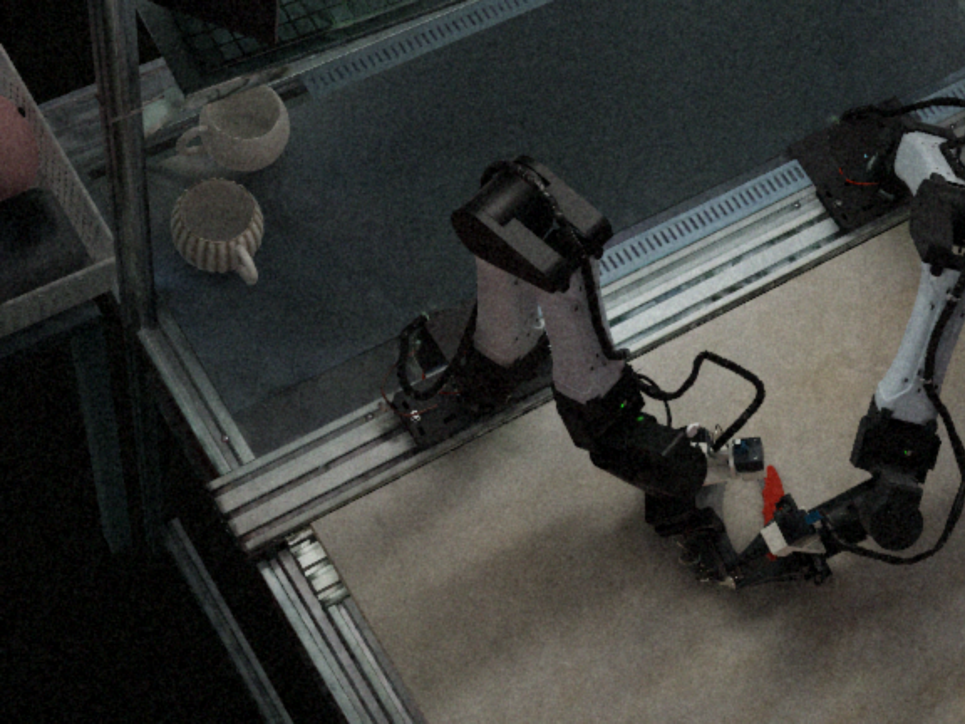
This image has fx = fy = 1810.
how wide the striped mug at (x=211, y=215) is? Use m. 0.10
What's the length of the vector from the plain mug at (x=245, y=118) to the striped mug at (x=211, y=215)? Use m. 0.14
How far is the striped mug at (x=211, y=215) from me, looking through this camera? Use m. 2.07
